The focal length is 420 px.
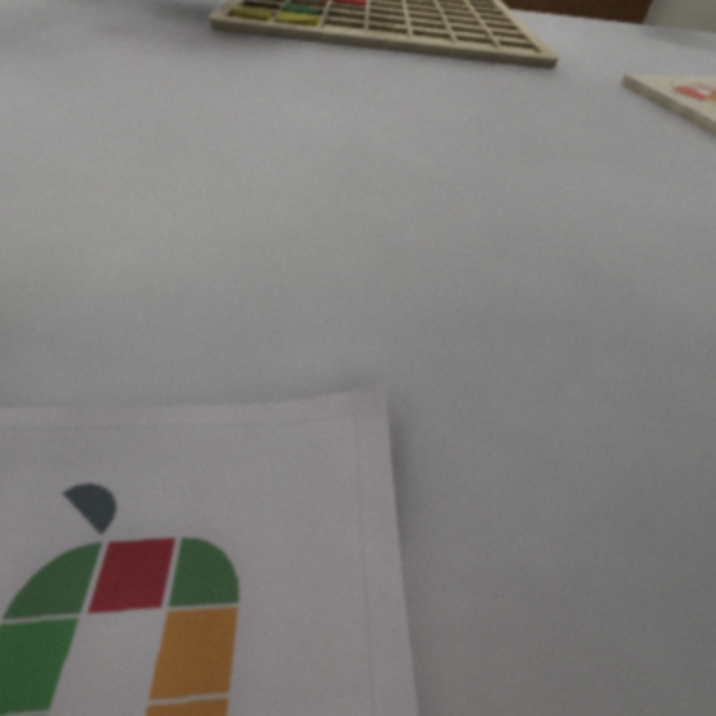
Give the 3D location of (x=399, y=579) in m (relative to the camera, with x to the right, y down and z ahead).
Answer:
(0.006, 0.034, 0.061)

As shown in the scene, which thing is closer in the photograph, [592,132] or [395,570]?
[395,570]

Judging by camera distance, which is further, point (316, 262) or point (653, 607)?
point (316, 262)

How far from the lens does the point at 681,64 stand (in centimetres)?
34.6

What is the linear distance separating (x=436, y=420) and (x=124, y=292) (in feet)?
0.268

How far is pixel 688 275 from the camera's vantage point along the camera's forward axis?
0.432ft

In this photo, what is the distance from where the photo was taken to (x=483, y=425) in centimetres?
8.5

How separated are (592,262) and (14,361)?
0.502 feet

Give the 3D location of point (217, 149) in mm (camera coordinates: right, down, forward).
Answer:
(-52, -76, 171)

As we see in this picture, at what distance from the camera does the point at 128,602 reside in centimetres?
5.8

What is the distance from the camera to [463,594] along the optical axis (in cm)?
6.2

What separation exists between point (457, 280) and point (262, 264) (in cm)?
5.4

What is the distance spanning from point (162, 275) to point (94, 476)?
59 mm

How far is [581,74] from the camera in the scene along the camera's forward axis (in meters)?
0.298

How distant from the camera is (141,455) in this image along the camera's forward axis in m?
0.075

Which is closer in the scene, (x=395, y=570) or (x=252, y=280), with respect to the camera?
(x=395, y=570)

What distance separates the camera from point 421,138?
19.5 cm

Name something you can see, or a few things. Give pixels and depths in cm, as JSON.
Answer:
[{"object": "wooden grid board", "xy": [463, 15], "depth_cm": 38.0}]
